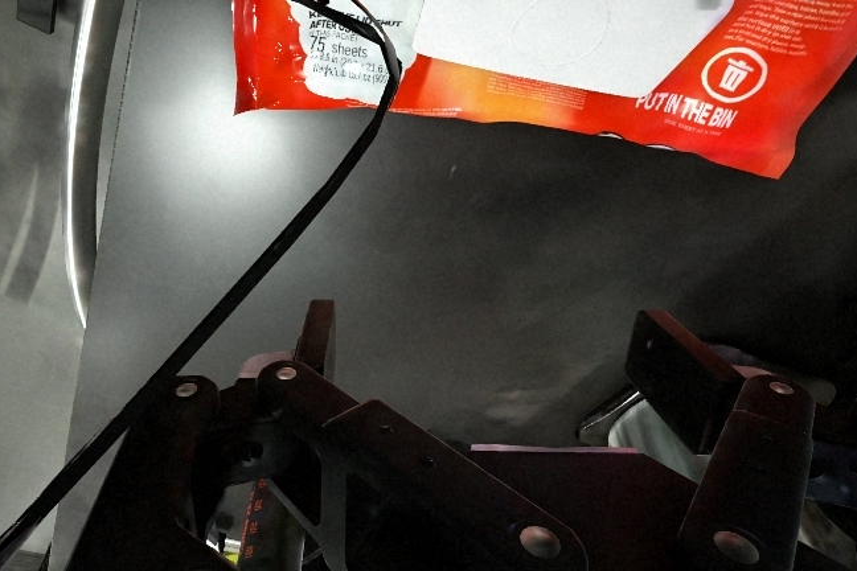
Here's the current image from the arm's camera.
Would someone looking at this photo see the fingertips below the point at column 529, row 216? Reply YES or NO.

YES.

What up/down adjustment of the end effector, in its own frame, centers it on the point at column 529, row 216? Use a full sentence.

The up/down offset of the point at column 529, row 216 from the tool axis, in gripper coordinates, is 0.8 inches down.

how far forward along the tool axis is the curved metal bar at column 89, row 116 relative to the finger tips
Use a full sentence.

Along the gripper's pointing direction, the curved metal bar at column 89, row 116 lies ahead of the fingertips by 10.2 inches.

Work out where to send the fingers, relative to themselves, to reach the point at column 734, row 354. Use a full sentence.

For the jaws to reach the point at column 734, row 354, they need to travel 9.6 inches right, 5.3 inches down and 8.0 inches forward.

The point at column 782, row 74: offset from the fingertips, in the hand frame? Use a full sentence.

Reaching the point at column 782, row 74 means the fingers travel 5.7 inches right, 2.6 inches up and 3.9 inches forward.

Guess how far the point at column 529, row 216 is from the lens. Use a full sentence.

The photo places the point at column 529, row 216 at a depth of 13.5 inches.

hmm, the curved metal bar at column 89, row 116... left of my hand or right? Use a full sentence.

Relative to my fingers, the curved metal bar at column 89, row 116 is on my left.

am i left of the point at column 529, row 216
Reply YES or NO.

YES.

